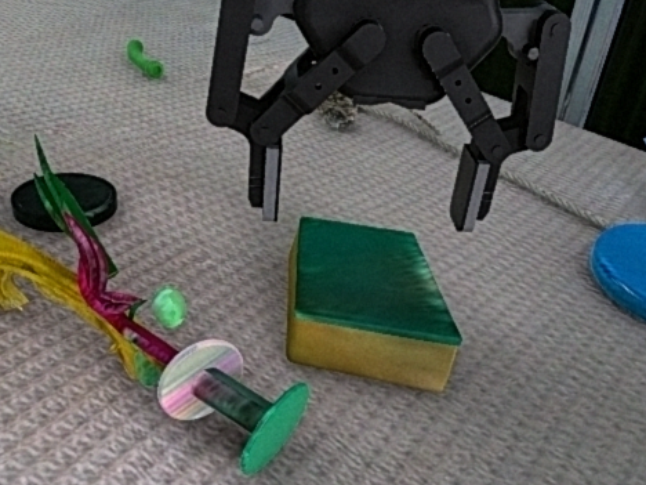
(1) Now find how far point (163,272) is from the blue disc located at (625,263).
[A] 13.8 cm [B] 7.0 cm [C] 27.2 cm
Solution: [C]
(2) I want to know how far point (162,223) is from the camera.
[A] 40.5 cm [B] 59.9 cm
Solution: [A]
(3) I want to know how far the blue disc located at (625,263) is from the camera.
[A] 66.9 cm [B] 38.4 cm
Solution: [B]
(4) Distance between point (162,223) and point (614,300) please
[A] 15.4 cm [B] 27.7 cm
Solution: [B]
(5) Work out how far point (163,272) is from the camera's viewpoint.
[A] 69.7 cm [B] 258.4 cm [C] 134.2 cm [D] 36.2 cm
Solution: [D]
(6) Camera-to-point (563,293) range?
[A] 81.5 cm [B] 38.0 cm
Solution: [B]
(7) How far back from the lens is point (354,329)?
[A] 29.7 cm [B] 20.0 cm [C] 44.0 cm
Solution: [A]
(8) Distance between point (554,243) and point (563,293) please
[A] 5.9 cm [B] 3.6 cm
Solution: [A]
